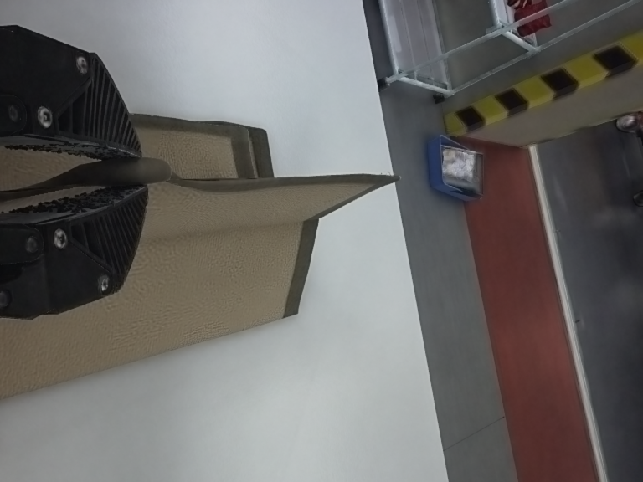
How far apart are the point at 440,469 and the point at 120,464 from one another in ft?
1.085

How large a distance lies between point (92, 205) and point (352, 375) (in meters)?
0.343

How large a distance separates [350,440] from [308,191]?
250mm

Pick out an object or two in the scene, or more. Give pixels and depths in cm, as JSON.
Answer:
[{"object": "rack", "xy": [412, 58], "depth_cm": 200.0}, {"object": "container", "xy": [465, 190], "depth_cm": 207.8}, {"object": "blue bin", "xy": [434, 156], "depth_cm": 206.1}]

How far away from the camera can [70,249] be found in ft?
0.446

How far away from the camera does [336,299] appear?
46.1 centimetres

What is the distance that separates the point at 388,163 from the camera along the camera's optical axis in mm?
551

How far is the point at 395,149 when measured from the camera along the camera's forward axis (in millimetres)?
1950

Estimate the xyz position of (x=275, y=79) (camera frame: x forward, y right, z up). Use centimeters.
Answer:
(46.1, -4.1, 14.6)

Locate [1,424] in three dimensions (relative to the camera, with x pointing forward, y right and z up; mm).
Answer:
(275, -172, -99)

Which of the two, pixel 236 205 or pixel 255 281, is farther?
pixel 255 281

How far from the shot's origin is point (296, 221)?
37.2cm

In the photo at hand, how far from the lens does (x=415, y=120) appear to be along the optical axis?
2087 mm

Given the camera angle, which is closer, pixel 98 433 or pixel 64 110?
pixel 64 110

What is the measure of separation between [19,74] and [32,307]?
5.4 cm

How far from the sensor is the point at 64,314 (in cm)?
27.6

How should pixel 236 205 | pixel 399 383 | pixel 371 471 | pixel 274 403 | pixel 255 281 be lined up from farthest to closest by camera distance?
pixel 399 383 → pixel 371 471 → pixel 274 403 → pixel 255 281 → pixel 236 205

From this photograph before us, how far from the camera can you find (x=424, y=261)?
6.365 ft
